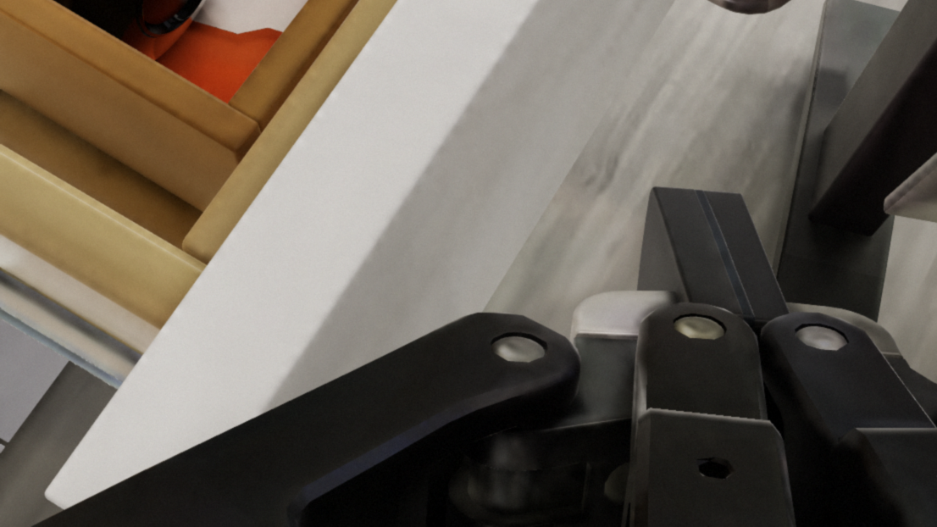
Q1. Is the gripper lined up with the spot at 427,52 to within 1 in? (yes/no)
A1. no

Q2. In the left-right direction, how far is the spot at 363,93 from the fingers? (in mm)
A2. left 46 mm

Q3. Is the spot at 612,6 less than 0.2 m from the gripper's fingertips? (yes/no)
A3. yes

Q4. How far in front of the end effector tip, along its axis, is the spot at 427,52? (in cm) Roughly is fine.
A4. 4 cm

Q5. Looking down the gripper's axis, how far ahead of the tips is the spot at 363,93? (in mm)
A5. 31 mm

